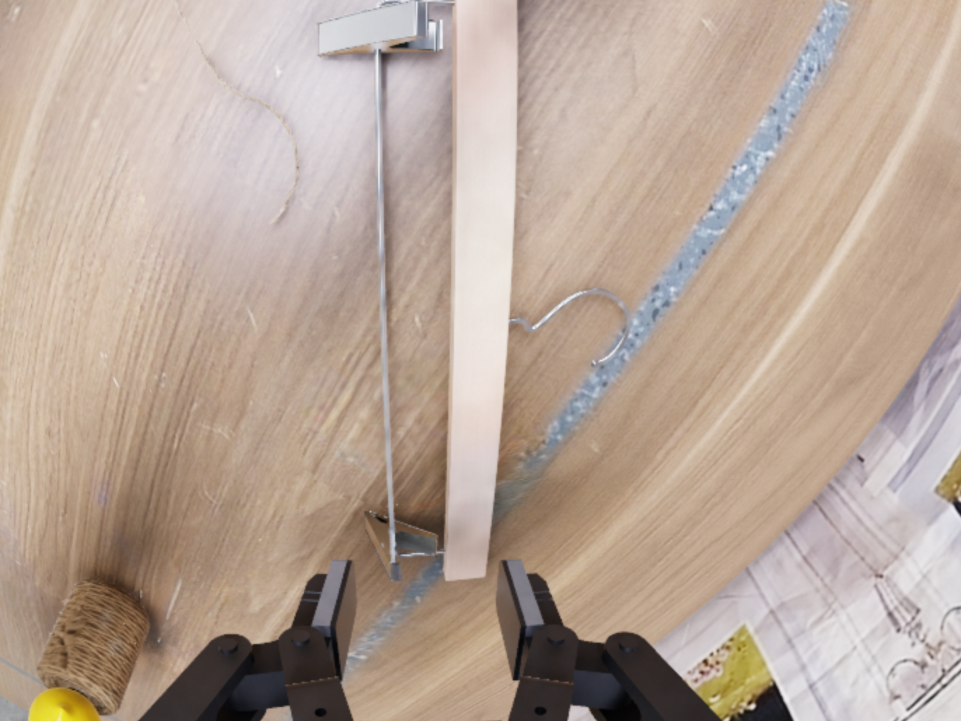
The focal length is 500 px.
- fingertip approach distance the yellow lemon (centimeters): 4
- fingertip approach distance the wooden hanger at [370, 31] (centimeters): 6
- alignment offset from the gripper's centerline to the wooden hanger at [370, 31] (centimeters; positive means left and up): [+2, +20]
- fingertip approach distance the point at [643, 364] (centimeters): 13
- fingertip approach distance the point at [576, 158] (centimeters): 10
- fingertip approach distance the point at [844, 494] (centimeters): 14
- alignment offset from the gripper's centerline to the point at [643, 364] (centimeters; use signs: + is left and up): [-13, +5]
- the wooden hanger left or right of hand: left
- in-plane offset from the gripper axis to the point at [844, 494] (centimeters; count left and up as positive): [-35, -6]
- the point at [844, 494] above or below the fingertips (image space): above
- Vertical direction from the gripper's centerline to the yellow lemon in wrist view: down
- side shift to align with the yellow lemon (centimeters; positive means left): +24
